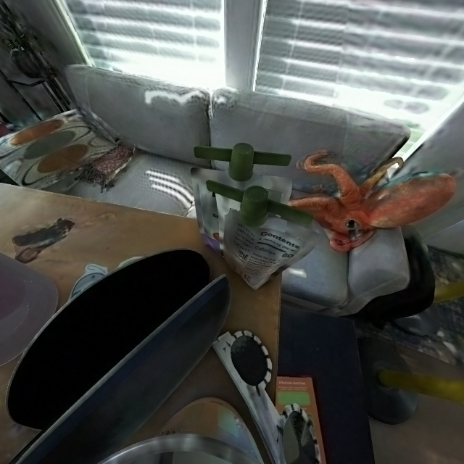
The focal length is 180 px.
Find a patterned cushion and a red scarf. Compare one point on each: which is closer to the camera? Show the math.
Patterned cushion: at (60, 149), depth ≈ 91.5 cm
Red scarf: at (107, 164), depth ≈ 102.2 cm
Comparison: 91.5 < 102.2
Closer: patterned cushion
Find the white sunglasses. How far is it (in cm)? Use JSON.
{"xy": [283, 438], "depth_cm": 12.2}
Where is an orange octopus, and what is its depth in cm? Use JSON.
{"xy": [426, 189], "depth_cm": 49.9}
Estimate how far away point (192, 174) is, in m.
0.139
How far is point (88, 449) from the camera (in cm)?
8.5
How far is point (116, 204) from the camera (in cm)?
25.3
